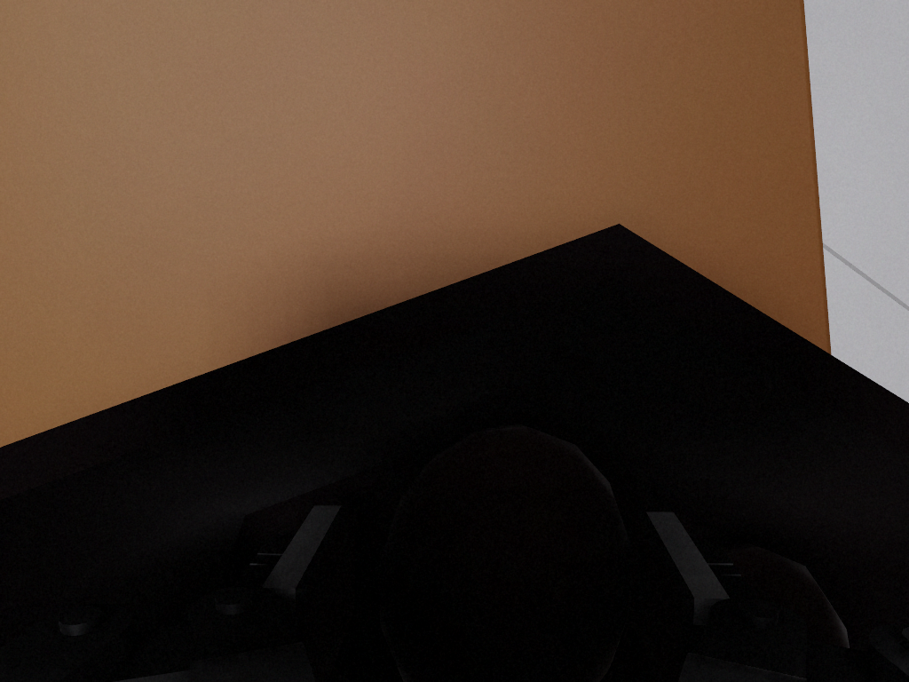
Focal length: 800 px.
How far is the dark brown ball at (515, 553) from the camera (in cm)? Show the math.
Real size ~ 4.4 cm
Edge pixels: (382, 553), (632, 553)
Apparent size = 632 - 382 = 250 px
Depth = focal length * real size / apparent size = 800 * 4.4 / 250 = 14.1 cm
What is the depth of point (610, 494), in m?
0.14
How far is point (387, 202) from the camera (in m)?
0.16
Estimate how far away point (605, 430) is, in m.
0.15
